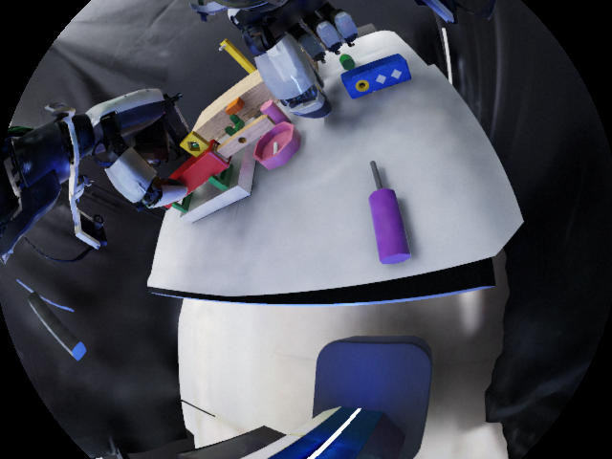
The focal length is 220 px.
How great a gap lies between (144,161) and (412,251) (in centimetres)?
23.9

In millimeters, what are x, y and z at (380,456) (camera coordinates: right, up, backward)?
(160, -492, -262)

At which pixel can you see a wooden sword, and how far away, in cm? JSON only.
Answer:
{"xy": [224, 150], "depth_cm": 19.1}

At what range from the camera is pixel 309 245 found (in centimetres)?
17.1

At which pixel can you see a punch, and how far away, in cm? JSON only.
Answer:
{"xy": [395, 249], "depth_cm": 11.5}

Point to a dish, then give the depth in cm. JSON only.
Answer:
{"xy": [280, 131], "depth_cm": 24.4}

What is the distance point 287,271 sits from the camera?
0.17m

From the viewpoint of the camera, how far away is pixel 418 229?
12.9 centimetres

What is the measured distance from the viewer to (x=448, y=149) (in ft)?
0.44

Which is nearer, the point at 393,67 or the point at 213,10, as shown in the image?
the point at 213,10

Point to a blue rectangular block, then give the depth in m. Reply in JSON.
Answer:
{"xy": [395, 73], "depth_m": 0.171}

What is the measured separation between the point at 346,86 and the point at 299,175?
11.1 centimetres

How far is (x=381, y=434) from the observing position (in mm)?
338

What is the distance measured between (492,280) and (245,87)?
38.8 cm

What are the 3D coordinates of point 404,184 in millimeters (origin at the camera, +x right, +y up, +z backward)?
(73, 33, -145)

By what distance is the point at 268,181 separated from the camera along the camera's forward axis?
0.753 feet

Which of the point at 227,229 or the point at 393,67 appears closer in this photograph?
the point at 393,67

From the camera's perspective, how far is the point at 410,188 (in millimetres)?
142

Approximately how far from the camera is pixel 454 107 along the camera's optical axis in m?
0.14

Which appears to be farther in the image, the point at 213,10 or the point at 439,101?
the point at 439,101

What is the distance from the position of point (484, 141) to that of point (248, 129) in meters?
0.20
